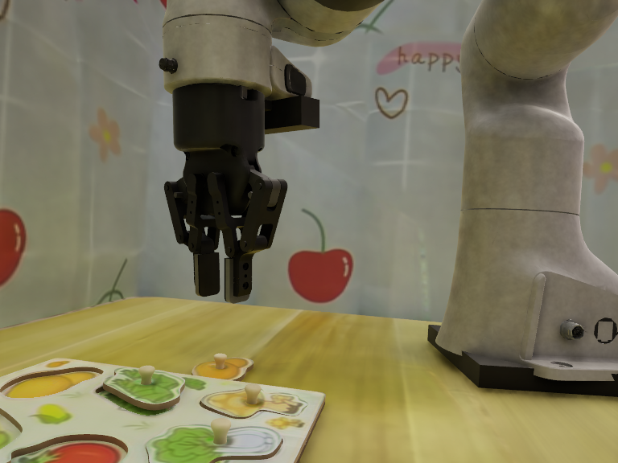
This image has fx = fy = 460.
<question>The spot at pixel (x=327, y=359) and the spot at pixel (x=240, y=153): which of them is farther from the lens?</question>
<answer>the spot at pixel (x=327, y=359)</answer>
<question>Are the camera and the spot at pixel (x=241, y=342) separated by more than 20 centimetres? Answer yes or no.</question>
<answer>yes</answer>
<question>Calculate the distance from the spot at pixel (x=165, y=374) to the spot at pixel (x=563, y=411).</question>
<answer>approximately 29.9 centimetres</answer>
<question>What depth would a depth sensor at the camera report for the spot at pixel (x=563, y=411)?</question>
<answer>approximately 35.0 centimetres</answer>
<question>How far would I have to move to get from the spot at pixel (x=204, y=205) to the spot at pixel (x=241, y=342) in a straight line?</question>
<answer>approximately 17.6 centimetres</answer>
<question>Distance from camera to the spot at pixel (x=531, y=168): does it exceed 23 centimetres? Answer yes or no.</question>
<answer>yes</answer>
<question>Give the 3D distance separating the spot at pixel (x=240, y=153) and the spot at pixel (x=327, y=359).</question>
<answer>approximately 21.9 centimetres</answer>
